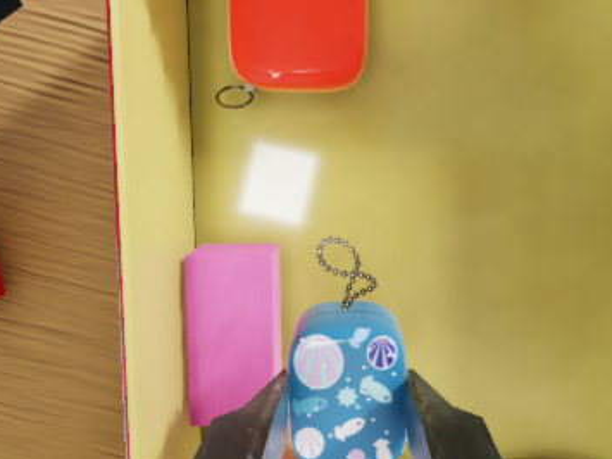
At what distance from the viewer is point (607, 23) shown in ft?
0.502

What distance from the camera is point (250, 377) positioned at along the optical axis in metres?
0.174

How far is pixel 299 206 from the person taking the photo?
0.586 ft

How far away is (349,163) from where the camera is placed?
0.569ft

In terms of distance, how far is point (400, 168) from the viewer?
172 mm

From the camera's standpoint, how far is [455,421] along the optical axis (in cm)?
9.8

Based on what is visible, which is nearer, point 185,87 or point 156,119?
point 156,119

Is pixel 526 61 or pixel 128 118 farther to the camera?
pixel 526 61

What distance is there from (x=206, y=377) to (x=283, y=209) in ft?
0.207

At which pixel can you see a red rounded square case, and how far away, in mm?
[285,38], 148 mm

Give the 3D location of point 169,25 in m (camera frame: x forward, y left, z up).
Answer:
(0.154, 0.044, 0.068)

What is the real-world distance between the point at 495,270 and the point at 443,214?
0.029 meters

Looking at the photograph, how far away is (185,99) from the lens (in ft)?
0.559

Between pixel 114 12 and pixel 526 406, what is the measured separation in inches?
7.57

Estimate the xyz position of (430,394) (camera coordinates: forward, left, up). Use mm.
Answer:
(112, -29, -36)

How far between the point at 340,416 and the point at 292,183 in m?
0.082

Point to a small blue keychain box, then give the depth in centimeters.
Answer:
[342,383], 12.6 centimeters

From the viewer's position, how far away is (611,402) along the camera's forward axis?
18.2 centimetres
